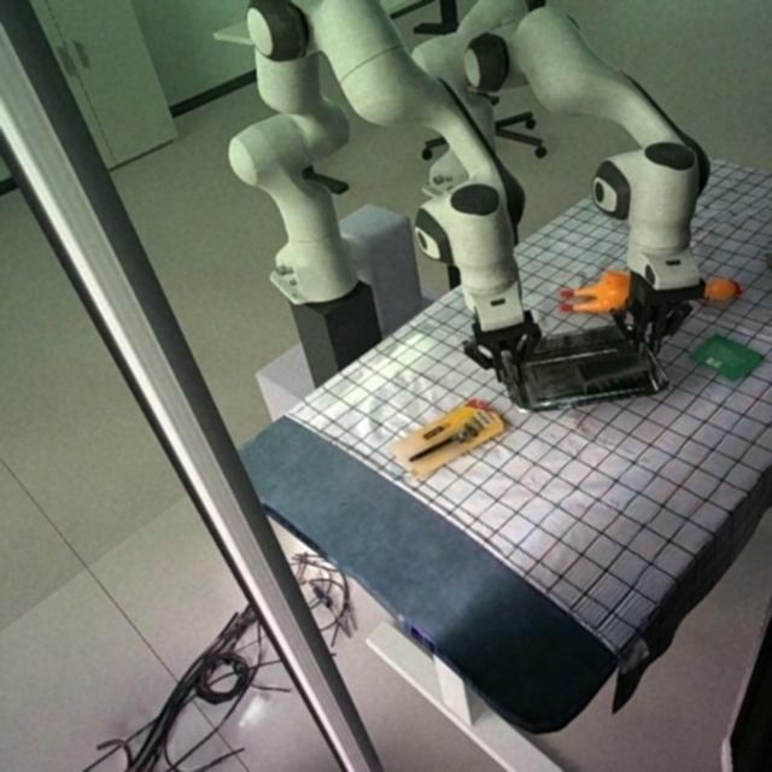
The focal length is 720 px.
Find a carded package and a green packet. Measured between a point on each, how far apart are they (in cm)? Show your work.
Carded package: at (451, 433), depth ≈ 120.6 cm
Green packet: at (732, 362), depth ≈ 124.6 cm
Gap in the image plane ≈ 50.3 cm
Depth gap = 124.6 - 120.6 = 4.0 cm
Distance = √(gap in the image plane² + depth gap²) = √(50.3² + 4.0²) = 50.5 cm
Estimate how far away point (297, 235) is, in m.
1.50
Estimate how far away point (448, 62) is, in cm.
157.8
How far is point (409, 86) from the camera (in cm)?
104.1
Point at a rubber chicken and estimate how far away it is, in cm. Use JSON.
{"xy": [618, 291], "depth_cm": 137.9}
